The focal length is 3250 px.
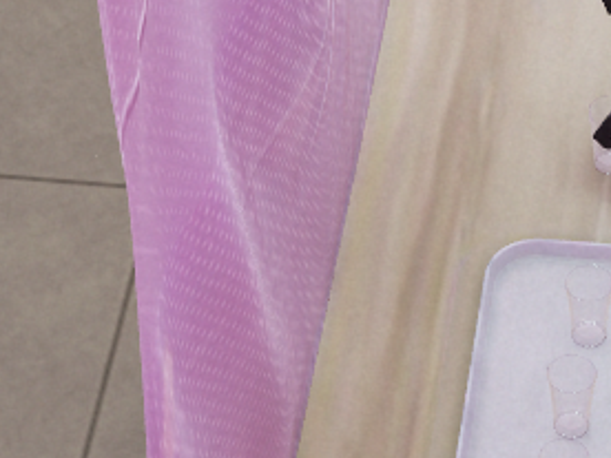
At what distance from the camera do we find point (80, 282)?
3301 millimetres

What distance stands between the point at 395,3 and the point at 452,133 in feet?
0.484

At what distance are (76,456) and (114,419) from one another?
57 mm

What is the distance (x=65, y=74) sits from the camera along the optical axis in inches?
138.10

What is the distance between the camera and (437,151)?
7.773 feet

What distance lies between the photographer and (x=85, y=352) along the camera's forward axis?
3236mm

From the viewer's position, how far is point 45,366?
3.227m

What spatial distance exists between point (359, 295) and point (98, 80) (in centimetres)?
126.5

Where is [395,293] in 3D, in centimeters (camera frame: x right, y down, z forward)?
(6.3, 4.5, 227.8)

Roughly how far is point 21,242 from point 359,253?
42.87 inches

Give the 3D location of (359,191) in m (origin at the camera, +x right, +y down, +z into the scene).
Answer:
(0.039, -0.027, 2.346)

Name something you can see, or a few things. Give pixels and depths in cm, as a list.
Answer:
- clear shot glass (594, 315): 220.1 cm

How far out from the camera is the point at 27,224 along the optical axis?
3.359 metres

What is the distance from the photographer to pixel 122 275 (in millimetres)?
3304

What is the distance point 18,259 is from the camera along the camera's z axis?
332.6 centimetres
